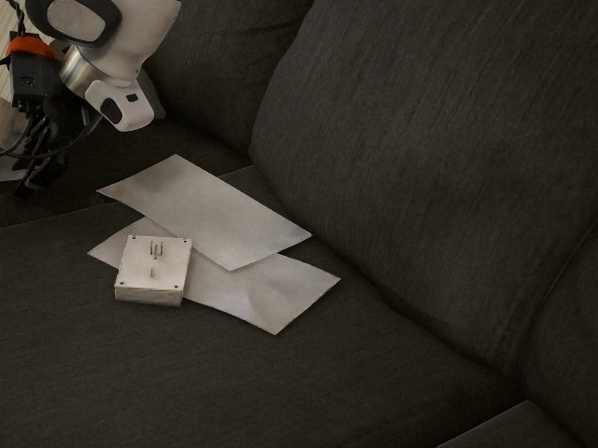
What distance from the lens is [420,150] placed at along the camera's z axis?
54.61 inches

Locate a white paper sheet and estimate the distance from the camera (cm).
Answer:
(294, 282), 148.8 cm

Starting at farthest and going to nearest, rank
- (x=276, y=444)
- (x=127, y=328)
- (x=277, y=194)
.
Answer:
1. (x=277, y=194)
2. (x=127, y=328)
3. (x=276, y=444)

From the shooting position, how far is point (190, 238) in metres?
1.550

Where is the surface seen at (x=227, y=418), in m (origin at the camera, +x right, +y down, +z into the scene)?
(-0.074, 0.201, 1.255)

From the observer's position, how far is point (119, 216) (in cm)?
159.5

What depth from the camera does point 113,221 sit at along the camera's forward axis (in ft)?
5.176

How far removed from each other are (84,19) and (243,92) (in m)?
0.378

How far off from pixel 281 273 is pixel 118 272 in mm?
202

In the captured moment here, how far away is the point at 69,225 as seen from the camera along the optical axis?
5.104 ft

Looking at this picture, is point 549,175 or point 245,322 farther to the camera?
point 245,322

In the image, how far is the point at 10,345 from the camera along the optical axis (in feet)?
4.337

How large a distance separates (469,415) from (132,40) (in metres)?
0.585

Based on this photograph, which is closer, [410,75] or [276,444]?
[276,444]

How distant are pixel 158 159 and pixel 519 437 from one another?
71.0 centimetres

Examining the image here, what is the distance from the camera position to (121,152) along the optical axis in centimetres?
175.6

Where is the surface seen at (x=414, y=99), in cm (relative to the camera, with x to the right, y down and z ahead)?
(13.2, -14.3, 139.5)

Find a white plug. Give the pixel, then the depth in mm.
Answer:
(160, 281), 1433 mm

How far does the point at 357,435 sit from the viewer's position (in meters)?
1.267
